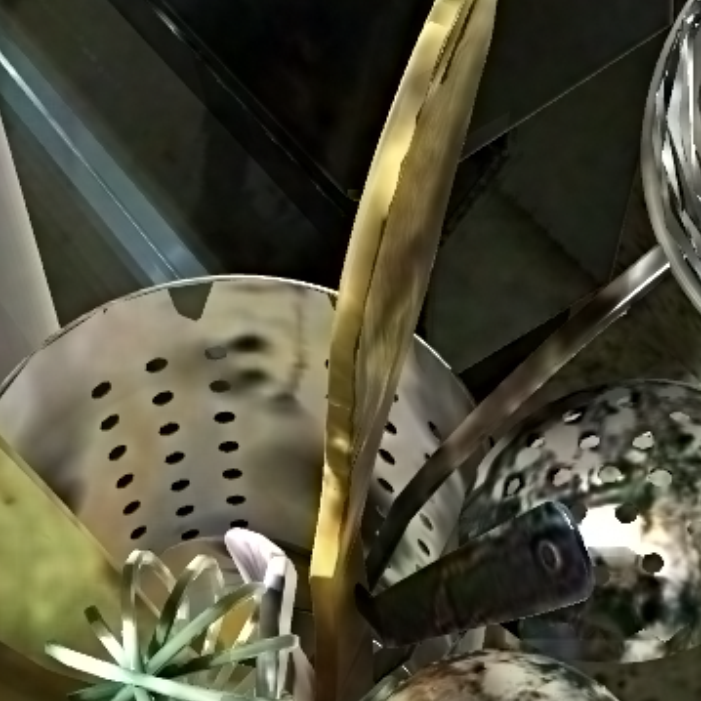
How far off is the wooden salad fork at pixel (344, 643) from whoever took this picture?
Roughly 13.1 inches
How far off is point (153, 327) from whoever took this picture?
Roughly 14.1 inches
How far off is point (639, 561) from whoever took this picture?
Roughly 11.1 inches
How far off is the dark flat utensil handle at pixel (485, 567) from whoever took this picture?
Roughly 11.0 inches
